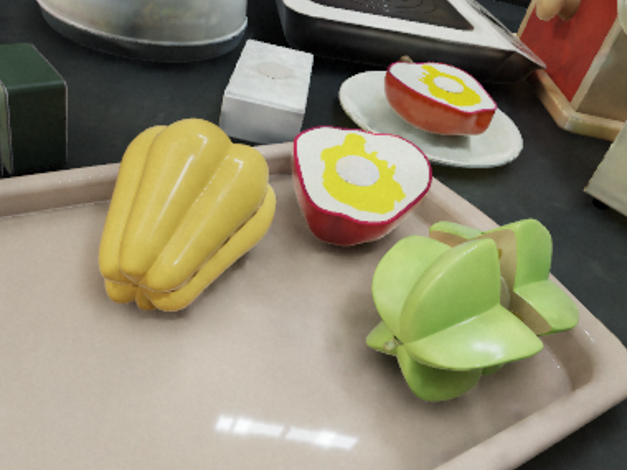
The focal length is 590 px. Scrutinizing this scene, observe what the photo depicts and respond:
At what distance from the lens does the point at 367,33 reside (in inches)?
13.59

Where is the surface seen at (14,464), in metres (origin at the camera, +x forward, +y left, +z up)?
(0.132, 0.068, -0.052)

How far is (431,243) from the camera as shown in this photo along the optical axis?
0.179 metres

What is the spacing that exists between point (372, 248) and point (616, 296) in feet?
0.339

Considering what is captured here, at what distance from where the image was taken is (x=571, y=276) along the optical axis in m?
0.249

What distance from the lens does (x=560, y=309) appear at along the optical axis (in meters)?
0.177

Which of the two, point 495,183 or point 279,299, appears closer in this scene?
point 279,299

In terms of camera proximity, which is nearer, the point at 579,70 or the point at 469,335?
the point at 469,335

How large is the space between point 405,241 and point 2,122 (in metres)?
0.146

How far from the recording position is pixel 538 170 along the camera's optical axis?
318 mm

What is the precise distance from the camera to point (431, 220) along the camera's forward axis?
0.813 ft

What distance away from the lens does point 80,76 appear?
28.4cm

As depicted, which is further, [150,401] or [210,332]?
[210,332]

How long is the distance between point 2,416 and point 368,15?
0.297m

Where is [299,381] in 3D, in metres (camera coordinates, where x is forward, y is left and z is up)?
(0.169, 0.004, -0.041)

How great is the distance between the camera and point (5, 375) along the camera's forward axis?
0.148m

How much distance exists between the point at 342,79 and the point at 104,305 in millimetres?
229
